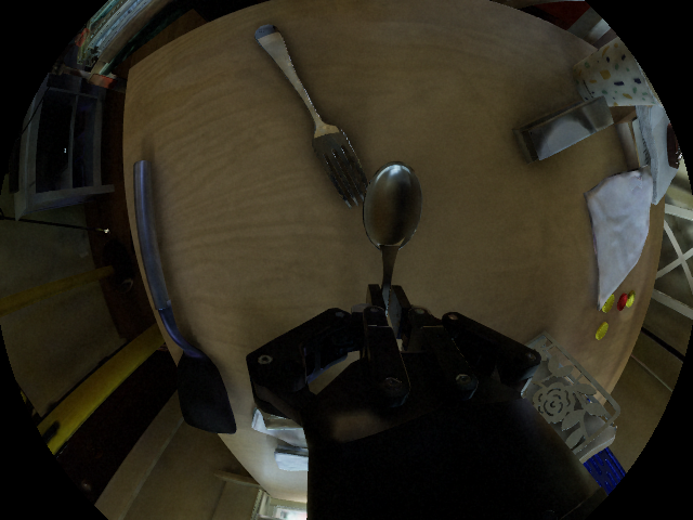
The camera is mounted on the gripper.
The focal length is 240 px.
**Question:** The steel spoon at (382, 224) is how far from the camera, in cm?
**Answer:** 16.0 centimetres

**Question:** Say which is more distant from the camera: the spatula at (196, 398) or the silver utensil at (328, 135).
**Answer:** The spatula

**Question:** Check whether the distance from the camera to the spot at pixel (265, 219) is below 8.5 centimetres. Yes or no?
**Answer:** No

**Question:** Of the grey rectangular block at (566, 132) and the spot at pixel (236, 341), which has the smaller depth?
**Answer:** The grey rectangular block at (566, 132)

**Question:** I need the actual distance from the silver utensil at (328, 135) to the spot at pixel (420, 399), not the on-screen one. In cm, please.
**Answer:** 17.8 centimetres

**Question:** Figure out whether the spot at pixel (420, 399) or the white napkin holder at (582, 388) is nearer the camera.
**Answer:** The spot at pixel (420, 399)

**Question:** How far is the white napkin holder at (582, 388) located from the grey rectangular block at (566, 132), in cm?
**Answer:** 24.3 centimetres

